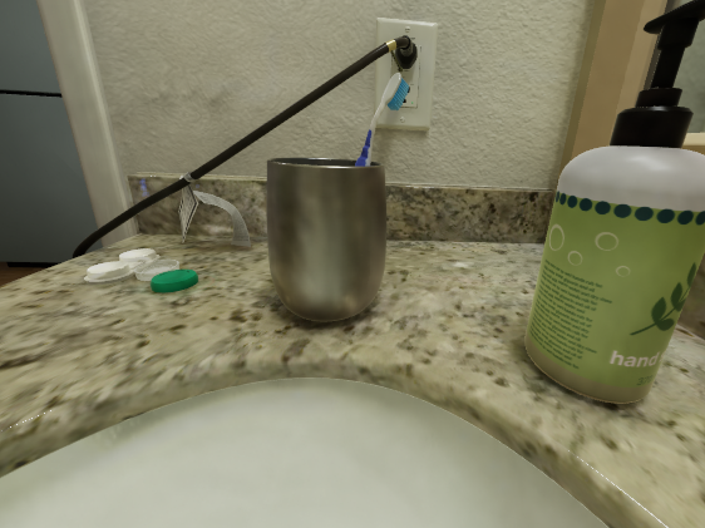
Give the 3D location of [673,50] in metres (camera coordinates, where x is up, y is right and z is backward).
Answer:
(0.092, 0.139, -0.094)

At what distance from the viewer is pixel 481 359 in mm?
173

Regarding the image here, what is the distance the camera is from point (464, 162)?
1.161 ft

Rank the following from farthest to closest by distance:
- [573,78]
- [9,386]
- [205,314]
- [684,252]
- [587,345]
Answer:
[573,78] > [205,314] > [9,386] > [587,345] > [684,252]

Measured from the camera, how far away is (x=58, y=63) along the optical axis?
35.4 cm

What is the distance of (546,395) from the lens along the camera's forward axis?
14.6cm

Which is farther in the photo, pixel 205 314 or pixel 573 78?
pixel 573 78

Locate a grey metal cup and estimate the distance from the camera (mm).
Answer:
[348,233], 180 mm

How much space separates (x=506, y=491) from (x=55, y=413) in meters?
0.226

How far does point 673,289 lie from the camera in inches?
4.18

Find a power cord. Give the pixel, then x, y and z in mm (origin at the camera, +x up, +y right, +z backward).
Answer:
(89, 240), at (30, -267, -353)

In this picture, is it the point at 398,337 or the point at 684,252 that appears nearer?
the point at 684,252

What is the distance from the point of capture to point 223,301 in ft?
0.822

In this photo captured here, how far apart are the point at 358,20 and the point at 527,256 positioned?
1.131 feet

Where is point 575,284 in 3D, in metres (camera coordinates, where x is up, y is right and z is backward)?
(-0.010, 0.113, -0.128)

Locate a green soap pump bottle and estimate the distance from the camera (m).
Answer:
(649, 225), 0.100 m

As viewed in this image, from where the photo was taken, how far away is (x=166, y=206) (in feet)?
1.308

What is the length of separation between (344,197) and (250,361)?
112 mm

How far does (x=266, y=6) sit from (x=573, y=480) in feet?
1.531

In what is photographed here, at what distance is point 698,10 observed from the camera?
0.271 ft
